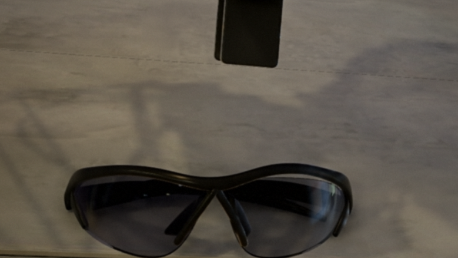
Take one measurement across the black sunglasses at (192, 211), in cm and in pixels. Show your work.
Real size: about 13.0 cm
Edges: (74, 213), (351, 210)
Apparent size = sqrt((351 - 74)^2 + (213 - 210)^2) = 277 px
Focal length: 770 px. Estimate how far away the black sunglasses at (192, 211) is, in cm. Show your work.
Depth = focal length * real size / apparent size = 770 * 13.0 / 277 = 36.1 cm
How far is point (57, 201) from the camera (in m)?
0.37
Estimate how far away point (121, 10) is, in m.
0.62
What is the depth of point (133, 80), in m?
0.50
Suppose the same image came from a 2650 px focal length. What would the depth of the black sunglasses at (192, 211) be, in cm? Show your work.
Depth = focal length * real size / apparent size = 2650 * 13.0 / 277 = 124.4 cm
